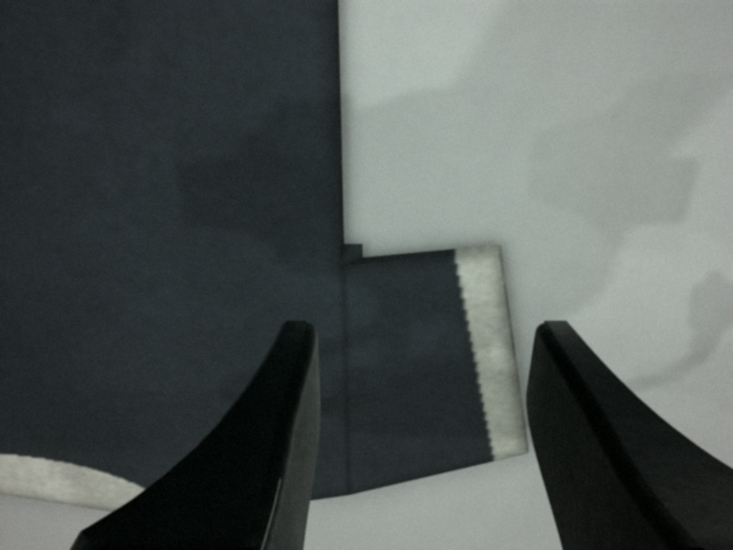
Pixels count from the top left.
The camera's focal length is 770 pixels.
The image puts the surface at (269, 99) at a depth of 22.1 cm.
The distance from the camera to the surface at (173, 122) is 22.6 cm.
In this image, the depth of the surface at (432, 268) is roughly 25.4 cm.
